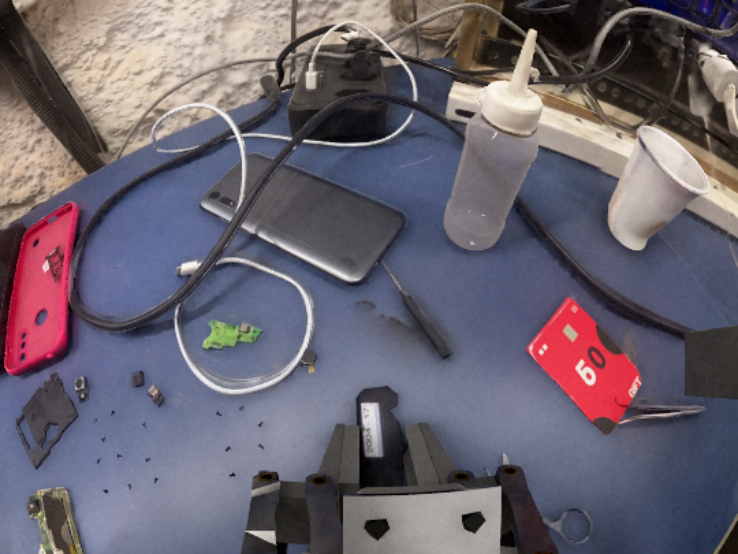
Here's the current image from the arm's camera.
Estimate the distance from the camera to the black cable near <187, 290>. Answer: Around 19.6 cm
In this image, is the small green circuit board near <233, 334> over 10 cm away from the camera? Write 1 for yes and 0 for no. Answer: 1
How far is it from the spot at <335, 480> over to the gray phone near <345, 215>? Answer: Around 18.3 cm
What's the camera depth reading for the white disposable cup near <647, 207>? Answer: Around 22.1 cm
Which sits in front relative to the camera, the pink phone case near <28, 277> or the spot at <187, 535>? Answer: The spot at <187, 535>
